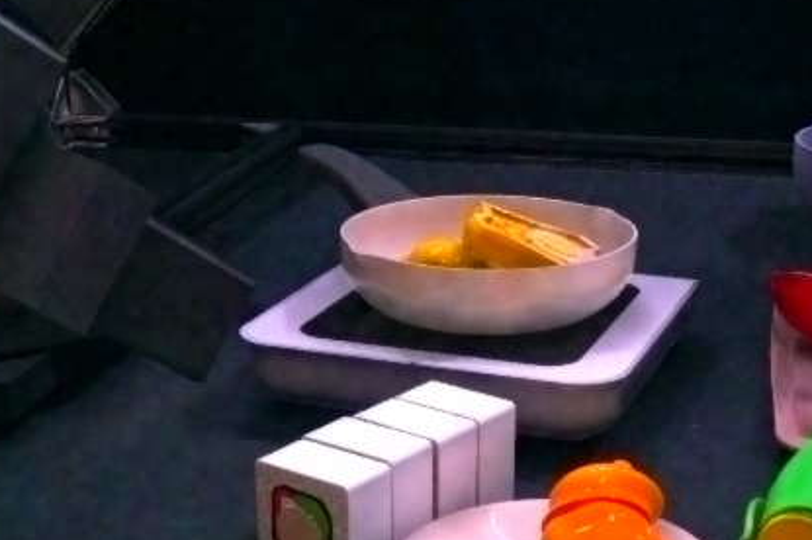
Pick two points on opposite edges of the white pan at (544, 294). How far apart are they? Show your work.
Actual size: about 11.8 cm
Opposite edges: (340, 228), (620, 292)
Apparent size = sqrt((620 - 340)^2 + (292 - 228)^2) = 287 px
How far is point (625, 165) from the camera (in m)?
1.011
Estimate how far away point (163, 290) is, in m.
0.301
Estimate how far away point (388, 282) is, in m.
0.587
